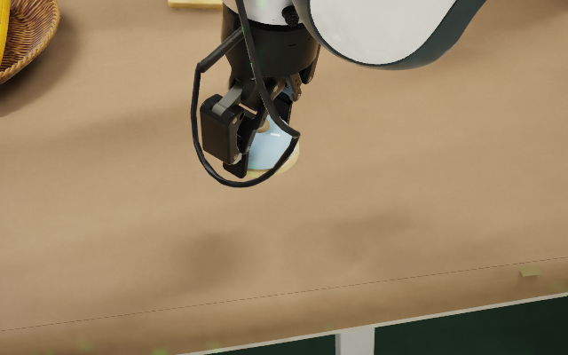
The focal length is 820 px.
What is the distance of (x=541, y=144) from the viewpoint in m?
0.845

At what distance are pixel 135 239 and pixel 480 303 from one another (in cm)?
32.3

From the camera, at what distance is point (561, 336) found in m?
1.558

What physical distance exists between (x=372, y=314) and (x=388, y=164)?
17.7 cm

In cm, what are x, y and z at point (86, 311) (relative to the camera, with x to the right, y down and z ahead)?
(-17.2, 11.7, 72.0)

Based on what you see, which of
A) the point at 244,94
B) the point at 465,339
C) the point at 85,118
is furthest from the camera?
the point at 465,339

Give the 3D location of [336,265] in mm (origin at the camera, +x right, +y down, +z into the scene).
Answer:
(48, 79, 742)

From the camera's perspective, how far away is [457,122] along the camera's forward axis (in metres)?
0.877

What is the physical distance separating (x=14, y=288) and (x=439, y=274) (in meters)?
0.381

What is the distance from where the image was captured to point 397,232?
767mm

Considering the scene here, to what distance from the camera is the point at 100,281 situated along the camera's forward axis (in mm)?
743

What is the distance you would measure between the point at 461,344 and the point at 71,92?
0.934 m

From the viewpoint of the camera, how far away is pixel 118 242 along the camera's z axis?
77.7cm

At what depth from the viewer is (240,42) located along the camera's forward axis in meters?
0.591

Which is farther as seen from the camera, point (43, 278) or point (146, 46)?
point (146, 46)

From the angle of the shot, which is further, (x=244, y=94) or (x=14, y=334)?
(x=14, y=334)

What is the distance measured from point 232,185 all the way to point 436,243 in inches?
11.99

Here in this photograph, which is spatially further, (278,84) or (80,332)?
(80,332)

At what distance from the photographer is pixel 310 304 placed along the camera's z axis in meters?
0.717

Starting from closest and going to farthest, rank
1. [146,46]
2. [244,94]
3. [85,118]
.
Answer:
[244,94] < [85,118] < [146,46]

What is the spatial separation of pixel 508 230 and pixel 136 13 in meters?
0.568

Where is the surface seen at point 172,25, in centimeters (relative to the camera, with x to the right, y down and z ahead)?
(-14.1, -19.3, 104.5)

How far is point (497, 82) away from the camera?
3.028ft
